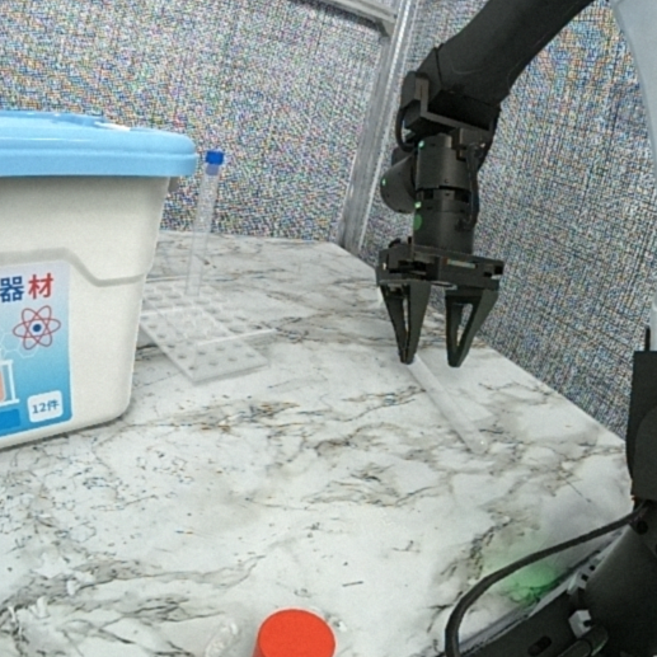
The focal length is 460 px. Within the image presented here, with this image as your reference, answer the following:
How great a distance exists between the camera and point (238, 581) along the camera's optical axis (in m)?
0.197

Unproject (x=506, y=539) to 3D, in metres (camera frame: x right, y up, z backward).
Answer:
(0.111, -0.134, -0.255)

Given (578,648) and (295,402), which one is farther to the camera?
(295,402)

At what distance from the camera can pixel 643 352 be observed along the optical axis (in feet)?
0.530

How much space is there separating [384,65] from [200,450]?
2.525ft

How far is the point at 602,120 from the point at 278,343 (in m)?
0.467

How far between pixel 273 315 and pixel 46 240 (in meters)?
0.321

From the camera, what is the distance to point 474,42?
12.29 inches

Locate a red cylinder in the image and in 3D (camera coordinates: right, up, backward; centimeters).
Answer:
(308, 646), at (-0.7, -11.5, -13.9)

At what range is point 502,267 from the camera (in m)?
0.389

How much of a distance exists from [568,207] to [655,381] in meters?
0.437

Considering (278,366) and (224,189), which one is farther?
(224,189)

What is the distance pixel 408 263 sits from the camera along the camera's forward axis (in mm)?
412

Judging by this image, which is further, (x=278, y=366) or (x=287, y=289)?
(x=287, y=289)

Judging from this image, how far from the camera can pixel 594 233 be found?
0.488 metres

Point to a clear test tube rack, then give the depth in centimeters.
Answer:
[233,353], 35.4 centimeters

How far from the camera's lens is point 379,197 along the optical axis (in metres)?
0.863

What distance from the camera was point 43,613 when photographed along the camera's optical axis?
14.7 centimetres

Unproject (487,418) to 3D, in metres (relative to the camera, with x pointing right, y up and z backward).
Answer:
(0.141, -0.081, -0.389)
